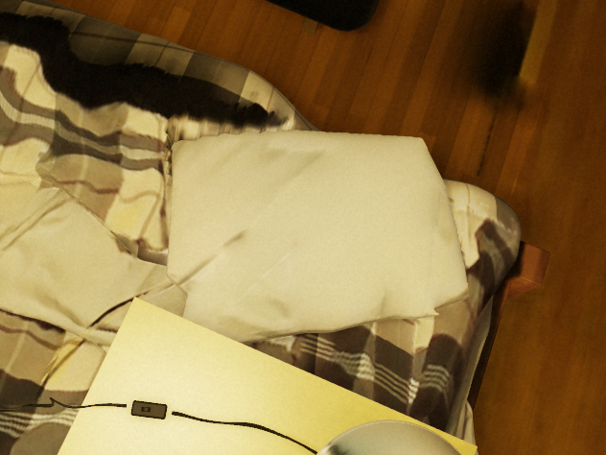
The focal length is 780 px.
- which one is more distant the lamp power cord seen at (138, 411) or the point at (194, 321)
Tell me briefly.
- The point at (194, 321), by depth.
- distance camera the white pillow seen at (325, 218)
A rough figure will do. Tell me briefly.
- 1.5 meters or so.
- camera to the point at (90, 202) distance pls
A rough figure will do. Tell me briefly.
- Looks like 1.6 meters.
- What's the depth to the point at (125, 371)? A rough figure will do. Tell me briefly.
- 1.1 meters from the camera.
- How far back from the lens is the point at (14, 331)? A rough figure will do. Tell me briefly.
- Close to 1.5 meters.
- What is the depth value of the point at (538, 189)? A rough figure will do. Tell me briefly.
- About 2.5 meters from the camera.
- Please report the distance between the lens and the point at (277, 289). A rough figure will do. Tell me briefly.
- Maybe 1.5 meters.
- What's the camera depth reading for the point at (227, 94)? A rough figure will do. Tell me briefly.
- Roughly 1.6 meters from the viewpoint.
